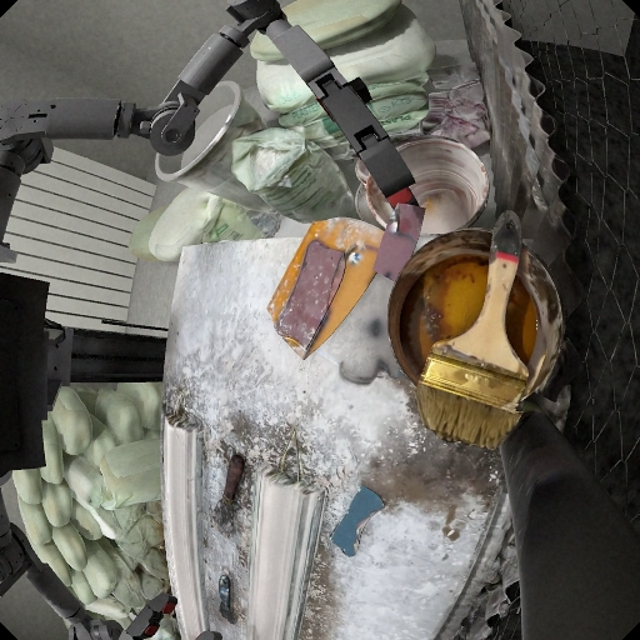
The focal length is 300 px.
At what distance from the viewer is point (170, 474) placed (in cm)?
50.4

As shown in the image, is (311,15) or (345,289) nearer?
(345,289)

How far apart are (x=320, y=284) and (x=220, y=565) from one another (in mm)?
606

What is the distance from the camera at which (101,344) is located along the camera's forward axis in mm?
679

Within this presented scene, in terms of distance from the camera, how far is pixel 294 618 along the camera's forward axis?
1.200 ft

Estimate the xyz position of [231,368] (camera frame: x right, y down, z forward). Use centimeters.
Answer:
(-14.9, 8.1, 49.3)

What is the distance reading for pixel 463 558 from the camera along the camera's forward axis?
0.945ft

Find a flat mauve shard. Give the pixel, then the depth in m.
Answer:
(399, 224), 0.384 m

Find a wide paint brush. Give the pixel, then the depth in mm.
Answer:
(478, 379), 243 mm

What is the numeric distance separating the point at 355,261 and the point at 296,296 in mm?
100

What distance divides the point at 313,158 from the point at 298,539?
1.098 metres

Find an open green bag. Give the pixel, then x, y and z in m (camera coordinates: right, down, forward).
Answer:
(316, 179), at (-0.011, -0.513, 1.027)

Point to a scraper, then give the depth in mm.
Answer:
(225, 526), 459 mm

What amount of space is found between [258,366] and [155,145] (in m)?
0.391

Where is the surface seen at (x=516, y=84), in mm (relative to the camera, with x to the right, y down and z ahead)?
(362, -434, 353)

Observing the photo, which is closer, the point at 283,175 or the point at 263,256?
the point at 263,256

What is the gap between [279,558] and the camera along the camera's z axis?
38.3cm

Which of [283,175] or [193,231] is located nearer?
[283,175]

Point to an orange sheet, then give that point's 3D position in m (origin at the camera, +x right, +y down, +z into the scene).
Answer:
[368,244], at (0.066, -0.104, 0.404)

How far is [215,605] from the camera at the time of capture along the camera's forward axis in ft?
1.531

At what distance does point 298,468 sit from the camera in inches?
16.07

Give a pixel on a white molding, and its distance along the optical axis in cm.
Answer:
(280, 564), 38.2 cm

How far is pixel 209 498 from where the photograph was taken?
0.492 metres
